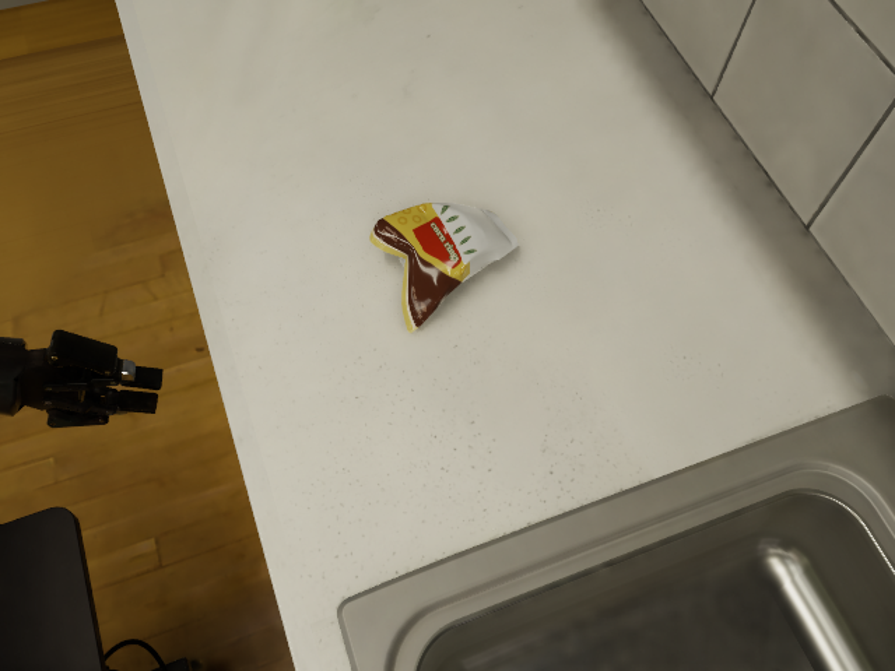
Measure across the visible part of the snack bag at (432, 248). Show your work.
True span ≈ 9.6 cm
Edges: (401, 210), (461, 283)
Span in the image = sqrt((461 - 401)^2 + (283 - 210)^2) = 94 px
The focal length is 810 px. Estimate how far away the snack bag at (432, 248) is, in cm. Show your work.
Distance from the camera = focal length * true span / span in the image = 810 * 9.6 / 94 = 82.7 cm
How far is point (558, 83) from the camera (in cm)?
96.2
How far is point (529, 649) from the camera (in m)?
0.757
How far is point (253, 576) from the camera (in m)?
1.503
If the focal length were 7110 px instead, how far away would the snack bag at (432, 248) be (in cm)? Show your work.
Distance from the camera = focal length * true span / span in the image = 7110 * 9.6 / 94 = 726.1 cm
